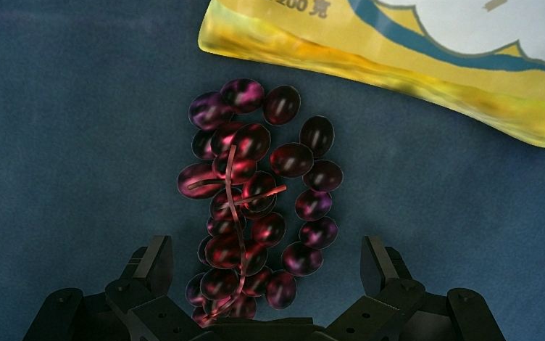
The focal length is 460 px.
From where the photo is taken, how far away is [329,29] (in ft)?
0.589

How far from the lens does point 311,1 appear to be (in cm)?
17.6

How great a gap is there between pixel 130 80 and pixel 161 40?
24 mm

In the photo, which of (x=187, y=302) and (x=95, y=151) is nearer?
(x=95, y=151)

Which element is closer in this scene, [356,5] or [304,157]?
[356,5]

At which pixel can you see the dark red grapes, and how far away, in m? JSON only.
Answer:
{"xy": [222, 281], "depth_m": 0.233}

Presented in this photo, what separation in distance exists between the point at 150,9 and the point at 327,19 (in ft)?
0.274

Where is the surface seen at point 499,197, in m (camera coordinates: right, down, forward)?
(0.118, 0.014, 0.240)

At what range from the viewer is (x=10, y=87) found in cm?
22.1

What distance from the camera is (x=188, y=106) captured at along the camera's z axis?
224mm

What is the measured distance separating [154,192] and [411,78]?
0.138 m

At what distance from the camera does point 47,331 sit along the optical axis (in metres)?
0.140

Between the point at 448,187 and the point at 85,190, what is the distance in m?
0.188

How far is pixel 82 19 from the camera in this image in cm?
21.0

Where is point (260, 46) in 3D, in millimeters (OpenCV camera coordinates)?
(-5, -51, 189)

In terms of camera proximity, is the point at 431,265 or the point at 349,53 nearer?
the point at 349,53

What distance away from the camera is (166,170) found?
23.6 cm

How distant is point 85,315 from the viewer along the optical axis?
15.5 cm
